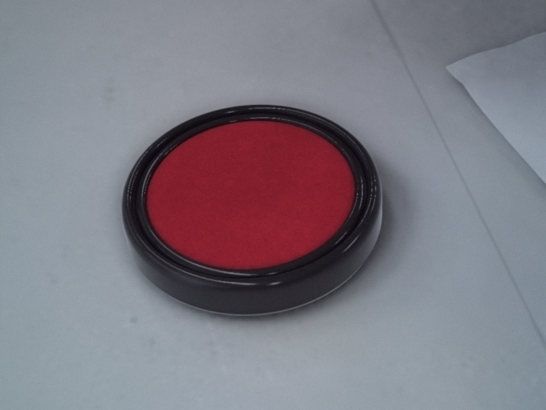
Give the depth of the spot at (135, 28) relative to the camera. Tell me briefly. Answer: It's roughly 0.54 meters from the lens.
Using depth, how far is the spot at (435, 228) from the spot at (135, 28)? Tell me briefly. Answer: I'd say 0.13 meters.
i need the depth for the spot at (300, 262)
Tell me briefly. Answer: Depth: 0.45 meters.
camera to the spot at (222, 166) distance pls
Tell me briefly. Answer: Depth: 0.47 meters.
Give me the range from the camera to the spot at (146, 242). Tell me briefly. Answer: Maybe 0.45 meters.
